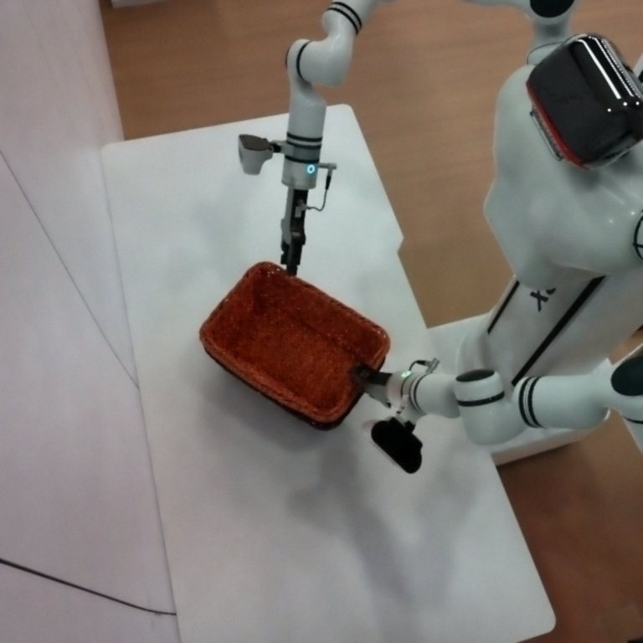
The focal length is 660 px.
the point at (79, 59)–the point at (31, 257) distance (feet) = 3
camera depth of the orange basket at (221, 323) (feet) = 4
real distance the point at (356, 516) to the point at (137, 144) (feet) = 3
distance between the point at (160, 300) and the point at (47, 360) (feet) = 2
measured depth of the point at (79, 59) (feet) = 5
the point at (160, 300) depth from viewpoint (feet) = 4
